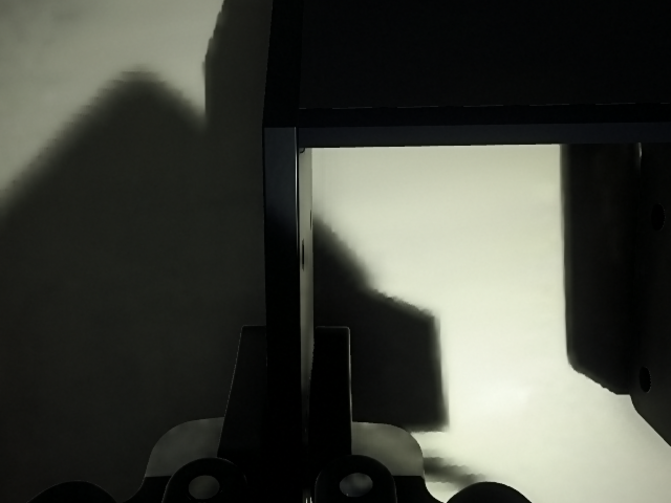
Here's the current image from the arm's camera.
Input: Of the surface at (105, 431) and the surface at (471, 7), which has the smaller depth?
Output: surface at (471, 7)
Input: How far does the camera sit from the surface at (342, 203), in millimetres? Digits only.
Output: 174
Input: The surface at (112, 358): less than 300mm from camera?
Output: Yes.
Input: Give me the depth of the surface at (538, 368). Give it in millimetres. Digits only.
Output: 177
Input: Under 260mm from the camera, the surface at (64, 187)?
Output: Yes.
